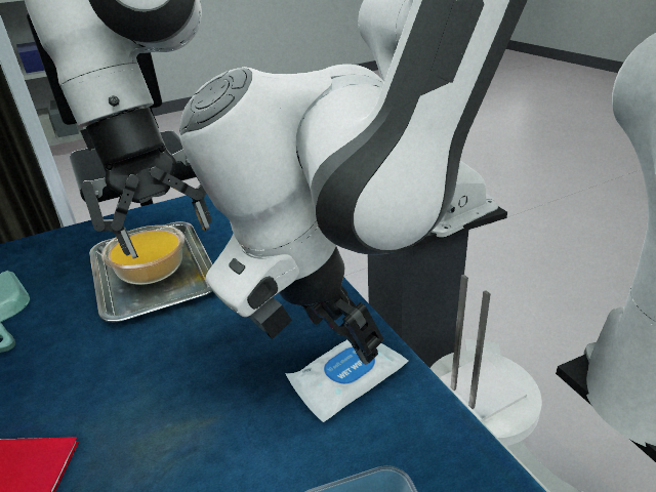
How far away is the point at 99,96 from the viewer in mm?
552

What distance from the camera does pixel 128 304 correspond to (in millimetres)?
798

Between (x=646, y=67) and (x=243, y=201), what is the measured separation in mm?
363

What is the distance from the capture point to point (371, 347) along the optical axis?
0.531 metres

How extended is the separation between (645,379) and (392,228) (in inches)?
14.05

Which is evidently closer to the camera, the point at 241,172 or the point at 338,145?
the point at 338,145

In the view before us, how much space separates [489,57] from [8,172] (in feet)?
3.684

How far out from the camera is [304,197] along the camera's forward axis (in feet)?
1.445

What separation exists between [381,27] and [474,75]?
53.8cm

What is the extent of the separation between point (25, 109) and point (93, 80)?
2.337 ft

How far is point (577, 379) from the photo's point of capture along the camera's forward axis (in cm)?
60.7

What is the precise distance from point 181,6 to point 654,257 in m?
0.498

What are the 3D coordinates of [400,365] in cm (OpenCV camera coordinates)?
(9.1, 15.1, 64.9)

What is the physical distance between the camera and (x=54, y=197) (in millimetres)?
1226

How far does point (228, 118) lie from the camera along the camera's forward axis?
0.367 m

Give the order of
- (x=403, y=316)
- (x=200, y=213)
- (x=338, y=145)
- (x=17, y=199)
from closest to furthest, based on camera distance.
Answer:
(x=338, y=145)
(x=200, y=213)
(x=403, y=316)
(x=17, y=199)

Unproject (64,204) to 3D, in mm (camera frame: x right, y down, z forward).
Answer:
(-640, -101, 1249)

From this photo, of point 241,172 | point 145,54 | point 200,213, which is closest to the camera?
point 241,172

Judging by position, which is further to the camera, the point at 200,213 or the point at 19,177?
the point at 19,177

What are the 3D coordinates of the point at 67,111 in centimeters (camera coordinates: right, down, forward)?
(-102.6, -53.0, 202.6)

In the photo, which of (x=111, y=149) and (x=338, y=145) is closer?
(x=338, y=145)

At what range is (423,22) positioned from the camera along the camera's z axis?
0.291 metres

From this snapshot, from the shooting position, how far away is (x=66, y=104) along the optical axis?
6.605 feet
